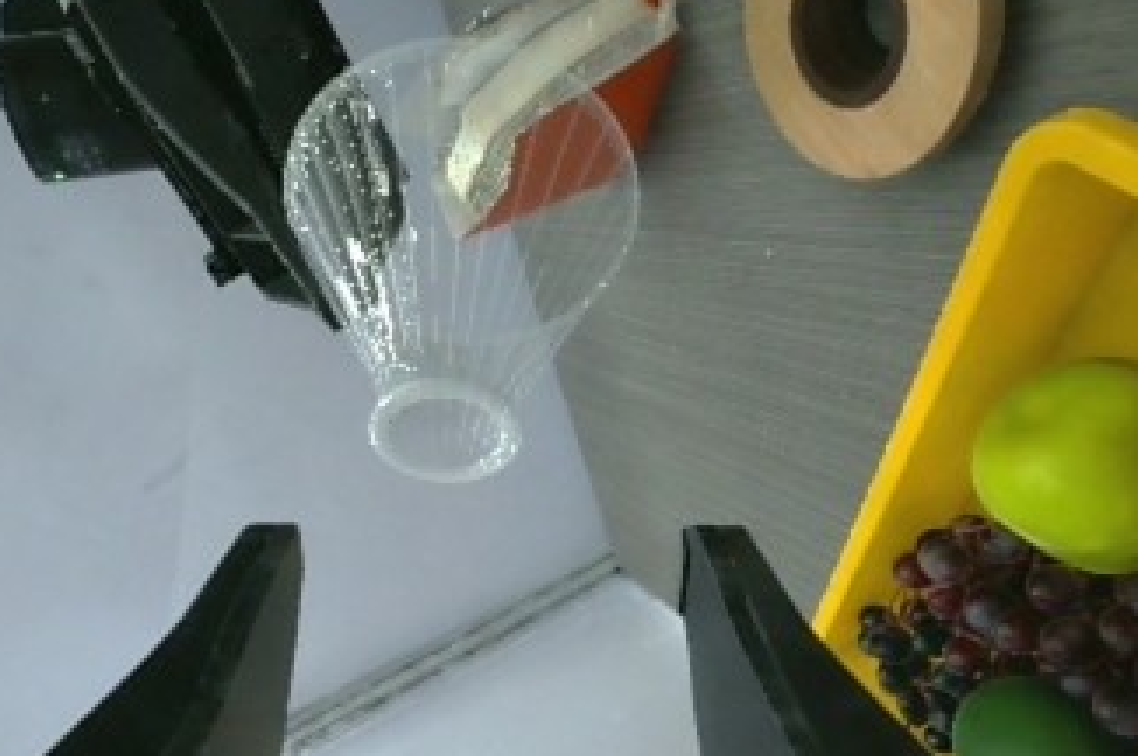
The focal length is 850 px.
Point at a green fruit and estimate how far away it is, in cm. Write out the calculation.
Location: (1045, 435)
Endpoints: (1071, 566), (1090, 357)
Size in the image = sqrt((1090 - 1071)**2 + (566 - 357)**2) = 210 px
True size ~ 7.7 cm
Depth = focal length * true size / size in the image = 850 * 7.7 / 210 = 31.2 cm
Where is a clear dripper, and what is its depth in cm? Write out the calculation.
Location: (484, 243)
Endpoints: (406, 42), (533, 381)
Size in the image = sqrt((533 - 406)**2 + (381 - 42)**2) = 362 px
True size ~ 8.4 cm
Depth = focal length * true size / size in the image = 850 * 8.4 / 362 = 19.7 cm
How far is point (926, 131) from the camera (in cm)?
32.4
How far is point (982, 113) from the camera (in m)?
0.331
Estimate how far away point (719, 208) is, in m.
0.508
